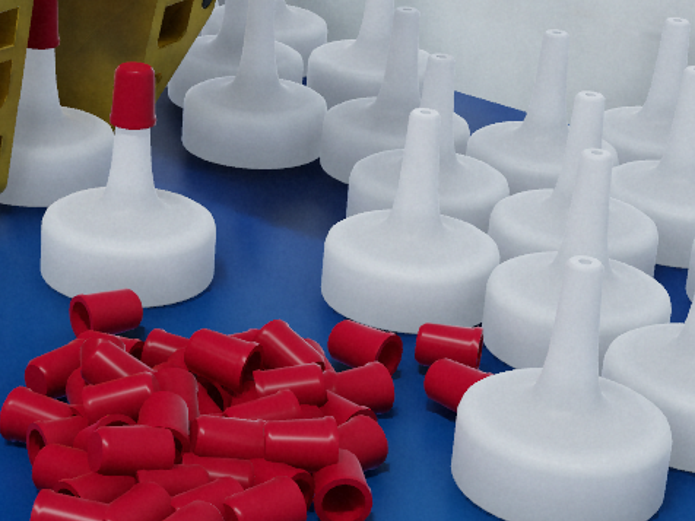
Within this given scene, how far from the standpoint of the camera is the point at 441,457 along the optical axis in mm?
286

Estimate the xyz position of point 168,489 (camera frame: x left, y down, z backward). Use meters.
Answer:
(0.025, 0.032, -0.258)

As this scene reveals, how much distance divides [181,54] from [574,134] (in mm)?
98

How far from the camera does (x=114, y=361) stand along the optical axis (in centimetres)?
27.9

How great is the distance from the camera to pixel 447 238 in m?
0.332

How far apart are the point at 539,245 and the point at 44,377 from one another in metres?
0.100

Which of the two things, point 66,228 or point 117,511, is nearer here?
point 117,511

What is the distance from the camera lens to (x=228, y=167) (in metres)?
0.396

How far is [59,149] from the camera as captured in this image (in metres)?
0.364

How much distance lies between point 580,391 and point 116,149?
0.103 m

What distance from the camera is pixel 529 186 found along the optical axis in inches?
14.84

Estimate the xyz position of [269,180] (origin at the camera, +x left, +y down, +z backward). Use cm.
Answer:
(1.7, -1.7, -39.1)

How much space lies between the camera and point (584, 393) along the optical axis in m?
0.271

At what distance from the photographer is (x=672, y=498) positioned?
280mm

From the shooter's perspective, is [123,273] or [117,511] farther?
[123,273]

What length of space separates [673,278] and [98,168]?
11.7 centimetres

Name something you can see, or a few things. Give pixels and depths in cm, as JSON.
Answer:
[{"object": "white nozzle", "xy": [370, 267], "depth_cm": 32.3}]
